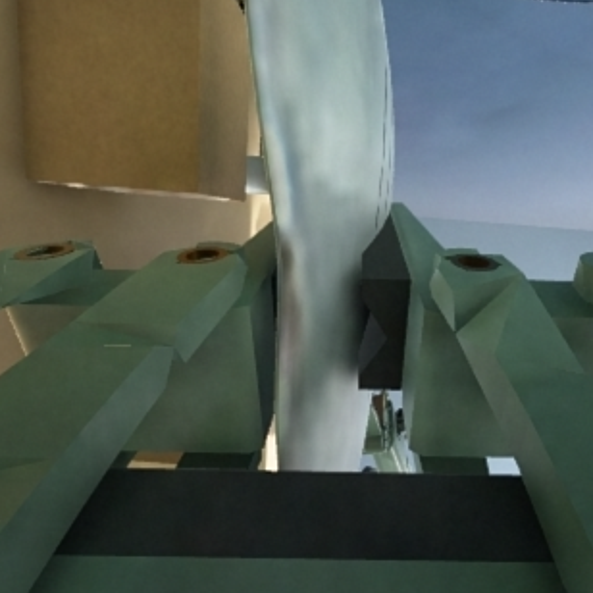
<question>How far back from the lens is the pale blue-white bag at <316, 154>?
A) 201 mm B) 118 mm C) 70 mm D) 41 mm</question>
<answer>D</answer>
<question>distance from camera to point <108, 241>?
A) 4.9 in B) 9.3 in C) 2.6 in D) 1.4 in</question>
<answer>B</answer>
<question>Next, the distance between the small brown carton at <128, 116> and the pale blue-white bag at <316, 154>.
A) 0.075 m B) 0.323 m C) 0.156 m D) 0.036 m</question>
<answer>C</answer>
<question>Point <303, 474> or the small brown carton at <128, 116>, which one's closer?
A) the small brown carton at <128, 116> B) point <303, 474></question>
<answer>B</answer>
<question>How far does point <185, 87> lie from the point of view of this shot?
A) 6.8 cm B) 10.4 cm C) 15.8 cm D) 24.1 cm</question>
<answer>C</answer>
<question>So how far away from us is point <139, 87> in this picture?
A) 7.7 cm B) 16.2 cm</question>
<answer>B</answer>
